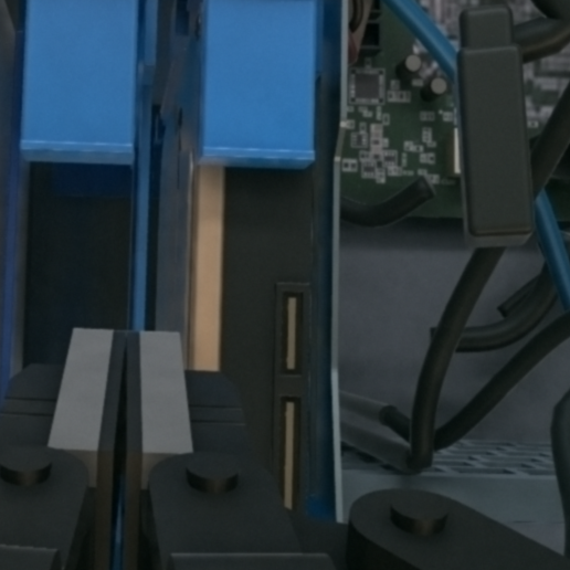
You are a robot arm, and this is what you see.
- How long is the disk power plug at [494, 71] in m?
- 0.028 metres
- Checking: how far is the caddy at [71, 96] from my camera right now in m?
- 0.195 metres
- Estimate the camera's range to the disk power plug at [494, 71]. (in m)
- 0.142 metres
